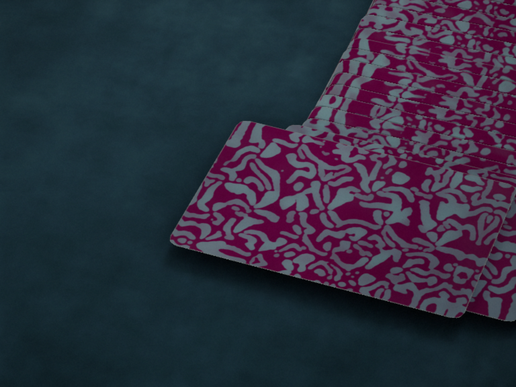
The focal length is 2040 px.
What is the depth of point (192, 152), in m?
0.620
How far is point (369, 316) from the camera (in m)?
0.568
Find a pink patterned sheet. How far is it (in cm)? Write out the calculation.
Location: (380, 227)
Endpoints: (204, 178), (489, 253)
Span in pixels = √((489 - 204)² + (253 - 178)²) = 295 px
Real span ≈ 8.7 cm
Depth = focal length × real span / span in pixels = 2040 × 8.7 / 295 = 60.2 cm
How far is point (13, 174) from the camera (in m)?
0.613
